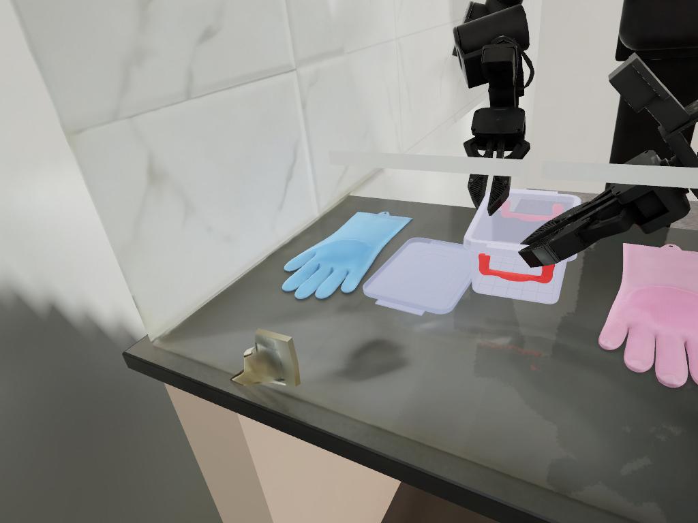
**depth of the spot at pixel (497, 28)
Measure in cm.**
Roughly 78.4 centimetres

**Quick one: depth of the pink glove at (666, 314) (cm)?**
Roughly 58.0 centimetres

**What is the true 3D distance from the blue glove at (352, 246) to the spot at pixel (664, 156) (cm)?**
Roughly 74.6 centimetres

**Can you tell if the plastic box lid at (418, 277) is closer to the camera than the spot at pixel (382, 236)?**
Yes

**Camera distance of the blue glove at (352, 246) (cm)?**
Roughly 84.0 centimetres

**The spot at pixel (461, 37) is how far from the camera (cm)?**
Roughly 80.2 centimetres

